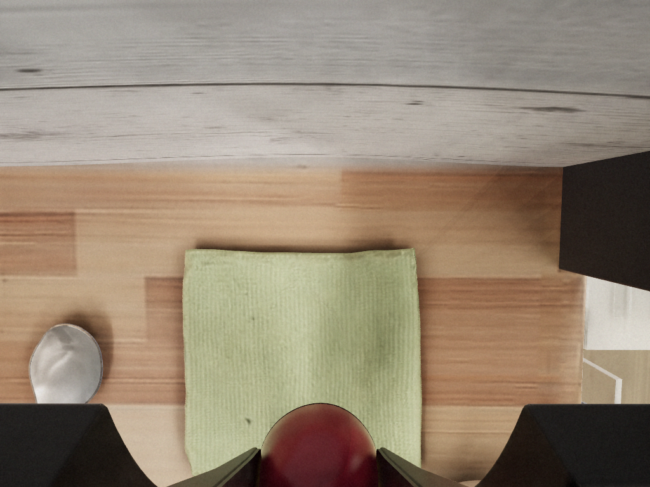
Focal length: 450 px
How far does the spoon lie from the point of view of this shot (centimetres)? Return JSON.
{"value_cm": 20.8}
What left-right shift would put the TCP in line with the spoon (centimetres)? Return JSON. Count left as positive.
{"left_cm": 12.0}
